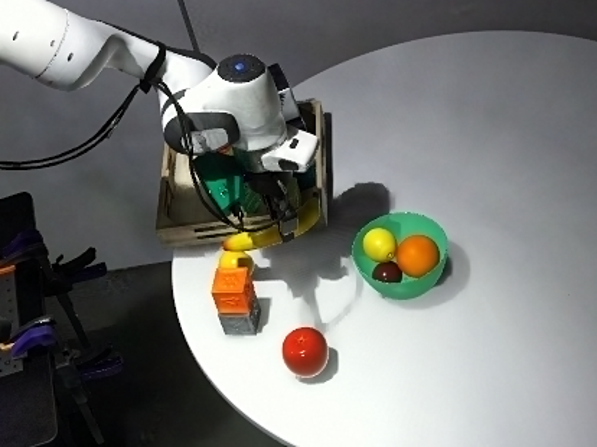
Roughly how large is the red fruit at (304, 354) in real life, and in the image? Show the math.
Real size ≈ 7.7 cm
Edge pixels: (304, 327), (304, 377)
Apparent size = 377 - 327 = 50 px
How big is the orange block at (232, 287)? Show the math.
Real size ≈ 7.3 cm
Edge pixels: (232, 268), (232, 312)
Apparent size = 312 - 268 = 44 px
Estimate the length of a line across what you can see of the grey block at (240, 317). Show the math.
Real size ≈ 7.4 cm
Edge pixels: (220, 324), (260, 311)
Apparent size = sqrt((260 - 220)^2 + (324 - 311)^2) = 42 px
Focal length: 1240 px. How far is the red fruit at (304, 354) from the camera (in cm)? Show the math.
Depth = focal length * real size / apparent size = 1240 * 7.7 / 50 = 191.0 cm
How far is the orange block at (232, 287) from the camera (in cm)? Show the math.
Depth = focal length * real size / apparent size = 1240 * 7.3 / 44 = 205.7 cm
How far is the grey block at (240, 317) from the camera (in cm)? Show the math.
Depth = focal length * real size / apparent size = 1240 * 7.4 / 42 = 218.5 cm
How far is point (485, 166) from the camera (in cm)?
217.1
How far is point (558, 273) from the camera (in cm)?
196.7
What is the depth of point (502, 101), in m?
2.27
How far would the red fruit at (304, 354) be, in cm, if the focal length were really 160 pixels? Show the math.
Depth = focal length * real size / apparent size = 160 * 7.7 / 50 = 24.6 cm
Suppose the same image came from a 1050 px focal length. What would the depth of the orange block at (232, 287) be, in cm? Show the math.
Depth = focal length * real size / apparent size = 1050 * 7.3 / 44 = 174.2 cm
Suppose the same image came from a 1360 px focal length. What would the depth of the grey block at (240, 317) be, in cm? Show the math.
Depth = focal length * real size / apparent size = 1360 * 7.4 / 42 = 239.6 cm
